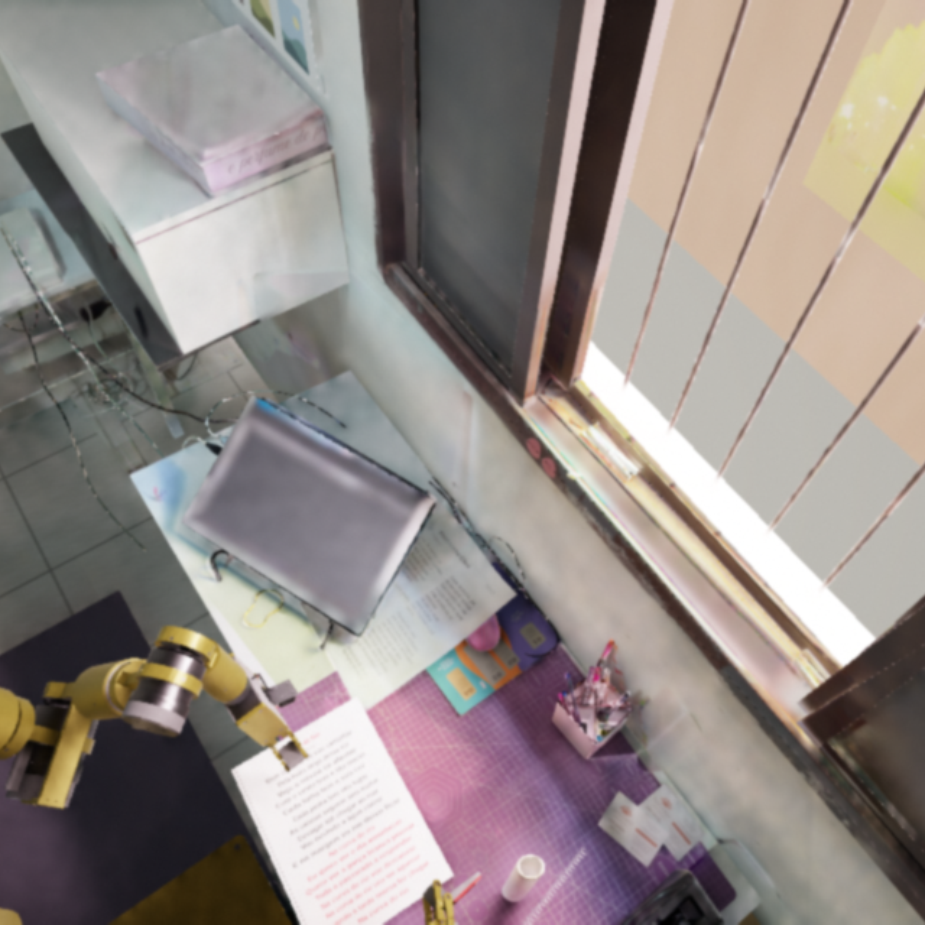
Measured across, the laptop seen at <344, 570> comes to 0.25 m.
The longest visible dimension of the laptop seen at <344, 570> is 0.37 m.
